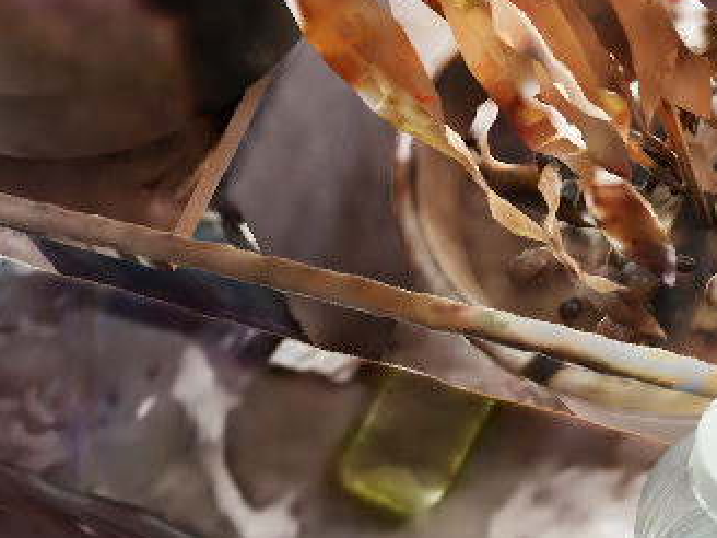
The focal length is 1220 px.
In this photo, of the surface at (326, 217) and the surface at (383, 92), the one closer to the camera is the surface at (383, 92).
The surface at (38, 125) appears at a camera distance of 39.3 centimeters.
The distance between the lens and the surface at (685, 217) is 45.8 centimeters.
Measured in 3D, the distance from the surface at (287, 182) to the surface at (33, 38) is 13.5 centimeters.
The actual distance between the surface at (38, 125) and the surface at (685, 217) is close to 23.5 centimeters.
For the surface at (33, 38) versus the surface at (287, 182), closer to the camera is the surface at (33, 38).
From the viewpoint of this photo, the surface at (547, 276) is 46.3 centimeters away.
